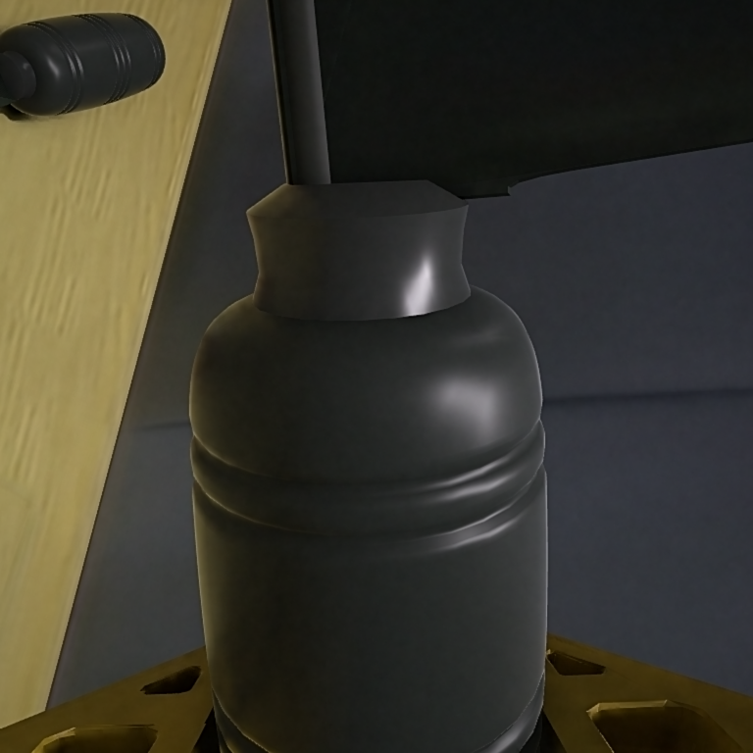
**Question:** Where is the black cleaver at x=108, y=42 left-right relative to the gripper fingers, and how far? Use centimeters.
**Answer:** From here, 11.4 centimeters to the left.

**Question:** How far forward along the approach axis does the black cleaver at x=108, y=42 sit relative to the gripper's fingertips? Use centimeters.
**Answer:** Approx. 28.0 centimeters.

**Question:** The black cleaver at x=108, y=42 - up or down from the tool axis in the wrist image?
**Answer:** Needs to go up.

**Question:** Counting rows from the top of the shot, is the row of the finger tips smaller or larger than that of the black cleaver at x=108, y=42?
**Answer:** The row number is larger for the finger tips.

